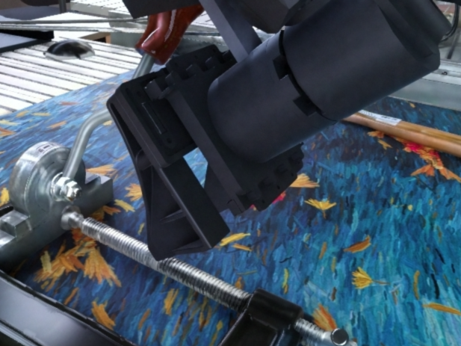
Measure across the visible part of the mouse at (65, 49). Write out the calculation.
Real size ≈ 9.7 cm
Edge pixels: (47, 49), (94, 49)
Size in the image = 94 − 47 = 47 px
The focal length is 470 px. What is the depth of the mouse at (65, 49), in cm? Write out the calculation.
Distance from the camera = focal length × real size / size in the image = 470 × 9.7 / 47 = 97.0 cm
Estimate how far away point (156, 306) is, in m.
0.374
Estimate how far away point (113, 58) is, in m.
1.003
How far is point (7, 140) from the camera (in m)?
0.628
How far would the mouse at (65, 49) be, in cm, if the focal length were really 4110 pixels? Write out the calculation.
Distance from the camera = focal length × real size / size in the image = 4110 × 9.7 / 47 = 848.2 cm
